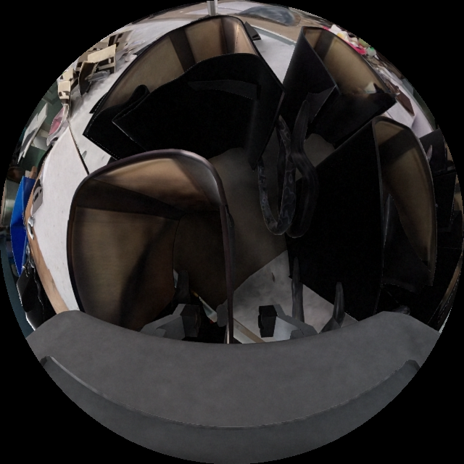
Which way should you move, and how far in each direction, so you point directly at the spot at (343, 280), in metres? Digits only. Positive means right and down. (0.111, -0.010)
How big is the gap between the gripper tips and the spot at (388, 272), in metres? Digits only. 0.197
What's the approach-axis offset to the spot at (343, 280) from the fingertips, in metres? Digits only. 0.021
